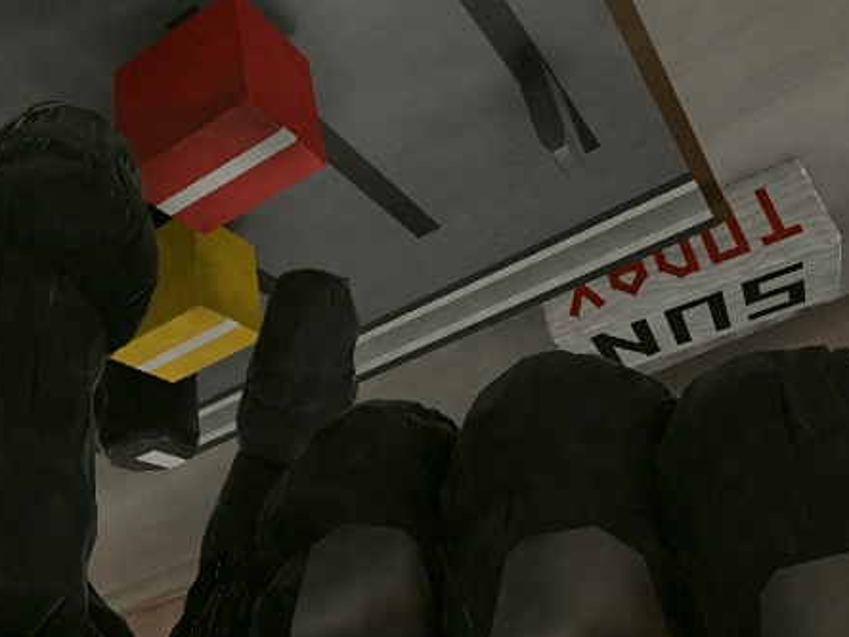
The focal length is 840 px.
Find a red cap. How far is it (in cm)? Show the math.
Position in the image: (222, 104)
Edge pixels: (170, 32), (266, 198)
Apparent span = sqrt((266 - 170)^2 + (198 - 32)^2) = 192 px
Physical span: about 2.7 cm
Distance = focal length * physical span / apparent span = 840 * 2.7 / 192 = 11.8 cm
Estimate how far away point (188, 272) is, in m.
0.151
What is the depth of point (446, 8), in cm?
13.4
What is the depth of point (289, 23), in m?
0.131
